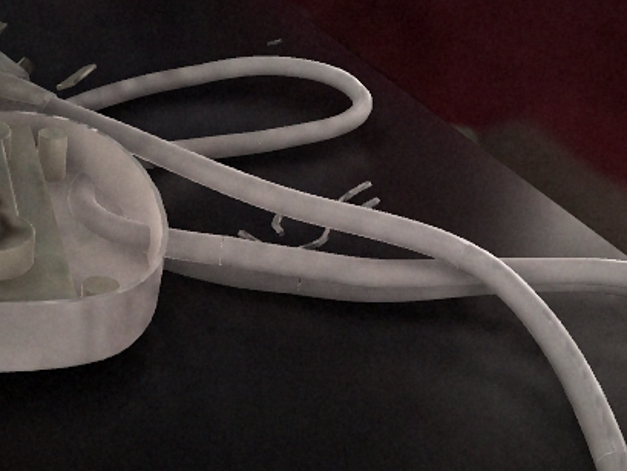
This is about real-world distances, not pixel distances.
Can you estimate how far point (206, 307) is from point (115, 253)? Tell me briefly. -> Looks like 1.0 in.
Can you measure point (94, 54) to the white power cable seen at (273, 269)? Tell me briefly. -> Looks like 7.4 in.
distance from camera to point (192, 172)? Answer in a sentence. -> The camera is 10.5 in from point (192, 172).
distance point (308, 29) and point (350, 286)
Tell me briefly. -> ~10.1 in
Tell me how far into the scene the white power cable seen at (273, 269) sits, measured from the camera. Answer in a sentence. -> I'd estimate 9.4 in.
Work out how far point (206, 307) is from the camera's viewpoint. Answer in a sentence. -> That's 9.7 in.
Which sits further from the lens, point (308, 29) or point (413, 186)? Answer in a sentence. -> It would be point (308, 29).
